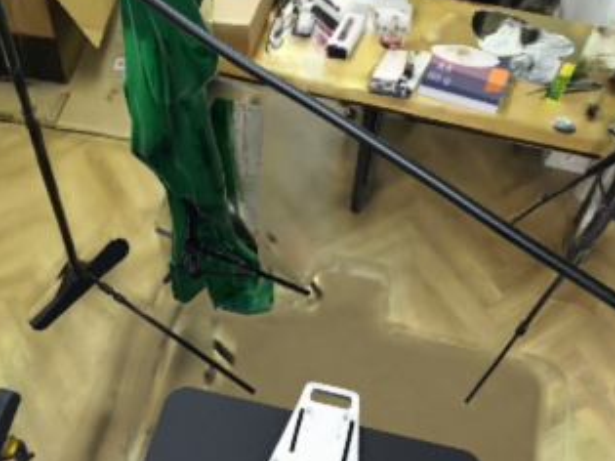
Question: Out of the white plate seen at column 319, row 440 and the spot at column 14, row 409, which one is the farther away?
Answer: the white plate seen at column 319, row 440

Question: Give the depth of the spot at column 250, row 430 relative to the camera. [meters]
Answer: approximately 1.75 meters

Question: In this picture, how far from the camera is the spot at column 270, row 426 in meters?
Answer: approximately 1.75 meters

Question: camera to the spot at column 317, row 385 distance pls
[meters]
Answer: approximately 1.79 meters

Question: Check whether the spot at column 4, row 391 lies at a greater depth than the spot at column 327, row 442. True or false?
Answer: false

Question: How far apart, point to point, are the spot at column 250, row 430 and the spot at column 14, row 409 in meters?
Answer: approximately 0.51 meters

